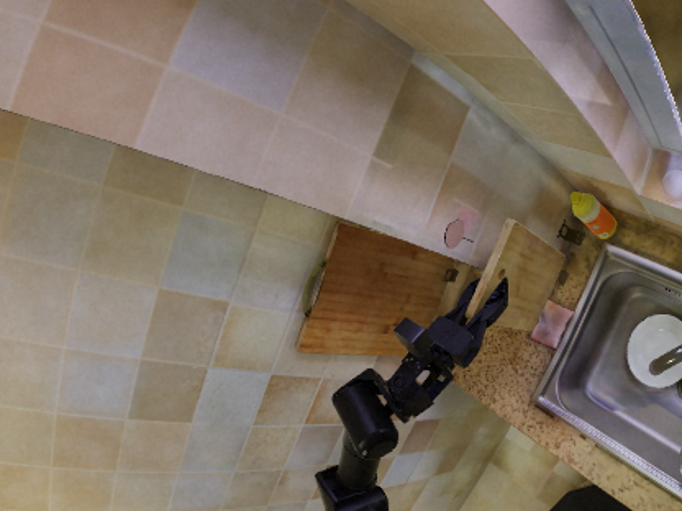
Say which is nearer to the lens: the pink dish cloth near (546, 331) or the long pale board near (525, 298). The long pale board
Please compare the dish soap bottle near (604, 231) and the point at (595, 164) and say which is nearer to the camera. The point at (595, 164)
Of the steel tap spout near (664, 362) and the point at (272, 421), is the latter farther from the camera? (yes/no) Yes
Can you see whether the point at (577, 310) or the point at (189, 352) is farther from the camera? The point at (577, 310)
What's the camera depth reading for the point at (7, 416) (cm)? 64.5 centimetres
